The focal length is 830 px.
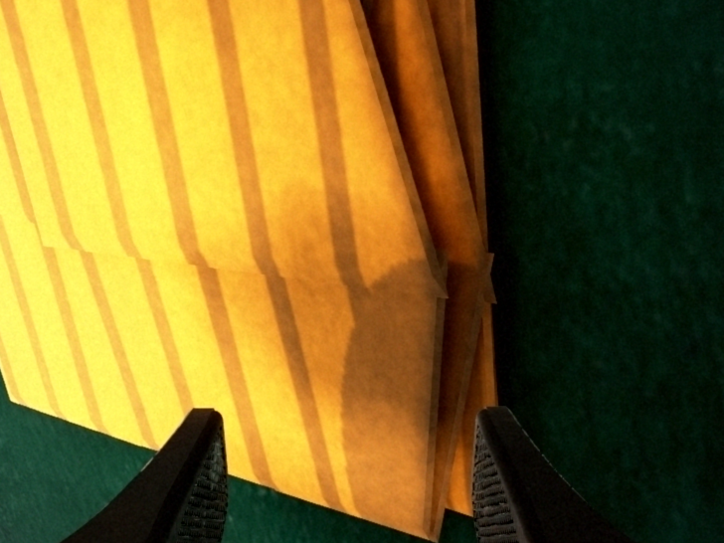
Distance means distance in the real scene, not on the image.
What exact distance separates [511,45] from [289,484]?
0.481ft

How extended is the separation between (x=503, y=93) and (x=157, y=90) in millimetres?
87

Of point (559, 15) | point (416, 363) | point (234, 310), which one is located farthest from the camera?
point (234, 310)

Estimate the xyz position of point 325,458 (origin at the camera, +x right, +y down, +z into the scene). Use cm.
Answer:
(-1.0, 5.4, 23.8)

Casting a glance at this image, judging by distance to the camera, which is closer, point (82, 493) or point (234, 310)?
point (234, 310)

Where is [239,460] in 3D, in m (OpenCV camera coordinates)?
(-0.039, 0.060, 0.263)

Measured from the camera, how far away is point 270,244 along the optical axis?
207 millimetres

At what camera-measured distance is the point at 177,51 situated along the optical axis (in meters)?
0.20

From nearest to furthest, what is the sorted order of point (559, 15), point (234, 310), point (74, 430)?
1. point (559, 15)
2. point (234, 310)
3. point (74, 430)

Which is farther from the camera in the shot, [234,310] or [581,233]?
[234,310]

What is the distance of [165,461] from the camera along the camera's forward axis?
0.14 m

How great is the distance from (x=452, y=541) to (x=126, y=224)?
5.27 inches

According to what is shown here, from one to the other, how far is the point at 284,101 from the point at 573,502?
0.354 feet

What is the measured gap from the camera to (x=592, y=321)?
0.20 m

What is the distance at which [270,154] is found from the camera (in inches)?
7.74

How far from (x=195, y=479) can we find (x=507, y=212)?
0.10 metres

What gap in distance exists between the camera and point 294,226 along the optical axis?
0.20 metres

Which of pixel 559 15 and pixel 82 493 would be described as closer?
pixel 559 15

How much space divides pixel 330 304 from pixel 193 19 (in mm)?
76

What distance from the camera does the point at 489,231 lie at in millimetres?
202

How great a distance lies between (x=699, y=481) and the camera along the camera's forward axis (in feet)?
0.64

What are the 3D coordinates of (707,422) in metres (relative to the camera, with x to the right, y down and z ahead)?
(0.078, 0.034, 0.188)

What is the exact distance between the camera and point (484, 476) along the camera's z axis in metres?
0.15
